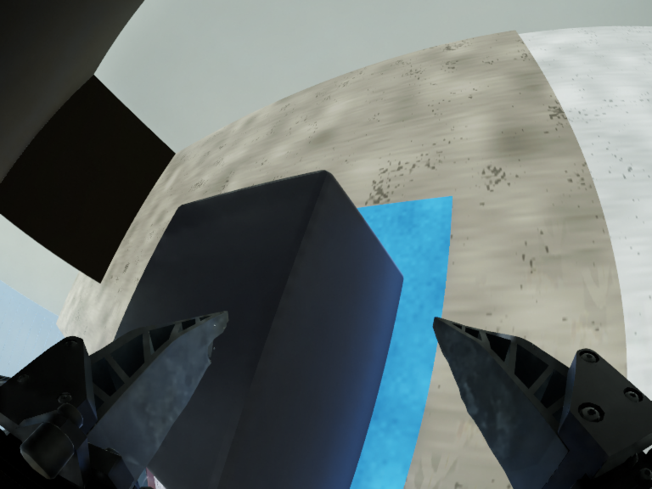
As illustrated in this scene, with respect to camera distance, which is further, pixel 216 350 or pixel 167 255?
pixel 167 255

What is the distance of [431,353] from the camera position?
210 millimetres

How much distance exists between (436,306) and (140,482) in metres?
0.41

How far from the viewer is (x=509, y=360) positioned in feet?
0.23

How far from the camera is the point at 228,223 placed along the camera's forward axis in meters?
0.19

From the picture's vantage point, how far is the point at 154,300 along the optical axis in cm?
19.1

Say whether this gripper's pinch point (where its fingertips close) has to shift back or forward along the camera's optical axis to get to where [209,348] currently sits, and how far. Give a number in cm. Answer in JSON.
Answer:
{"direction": "back", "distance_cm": 1.8}

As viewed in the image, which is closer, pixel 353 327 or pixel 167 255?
pixel 353 327

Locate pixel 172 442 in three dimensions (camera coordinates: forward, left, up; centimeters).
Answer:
(11.5, 7.4, -9.5)

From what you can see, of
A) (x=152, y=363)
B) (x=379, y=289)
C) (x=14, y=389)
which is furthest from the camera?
(x=379, y=289)

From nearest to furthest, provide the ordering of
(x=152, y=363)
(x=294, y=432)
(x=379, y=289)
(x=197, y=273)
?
(x=152, y=363), (x=294, y=432), (x=197, y=273), (x=379, y=289)

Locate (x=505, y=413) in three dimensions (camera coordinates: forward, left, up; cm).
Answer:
(6.0, -4.5, -4.2)

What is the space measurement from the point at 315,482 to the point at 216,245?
0.510 feet

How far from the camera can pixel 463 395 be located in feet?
0.28

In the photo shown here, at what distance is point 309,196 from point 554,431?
0.14 meters

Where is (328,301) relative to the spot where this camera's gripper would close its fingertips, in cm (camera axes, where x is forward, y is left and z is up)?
(4.2, 0.1, 0.0)

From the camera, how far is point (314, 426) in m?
0.14

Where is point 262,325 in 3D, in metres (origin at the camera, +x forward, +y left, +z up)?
(0.127, 0.027, -0.035)

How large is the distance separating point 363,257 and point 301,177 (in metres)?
0.06

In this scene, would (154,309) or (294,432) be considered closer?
(294,432)

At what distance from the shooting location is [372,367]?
0.657 ft

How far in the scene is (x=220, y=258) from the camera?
173mm

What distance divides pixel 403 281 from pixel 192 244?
0.17 meters

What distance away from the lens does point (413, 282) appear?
25.1cm

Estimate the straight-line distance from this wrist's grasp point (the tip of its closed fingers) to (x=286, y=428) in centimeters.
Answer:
6.1

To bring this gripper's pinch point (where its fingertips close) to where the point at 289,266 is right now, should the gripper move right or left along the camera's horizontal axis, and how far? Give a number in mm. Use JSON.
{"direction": "left", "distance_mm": 19}
